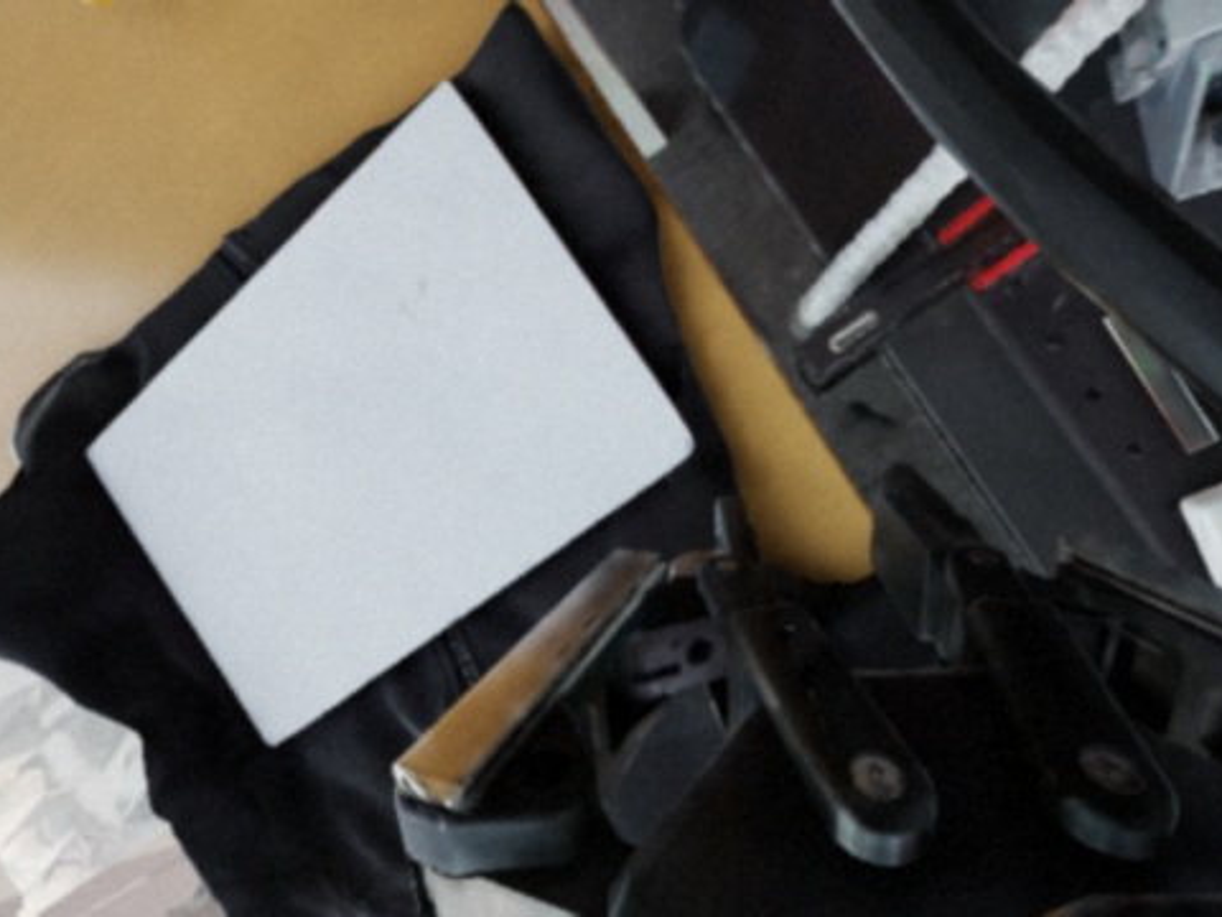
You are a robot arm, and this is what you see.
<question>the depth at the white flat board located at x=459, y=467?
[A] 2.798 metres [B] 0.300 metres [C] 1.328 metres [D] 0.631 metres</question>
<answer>B</answer>
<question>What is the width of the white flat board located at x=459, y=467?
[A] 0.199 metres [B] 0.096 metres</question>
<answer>A</answer>
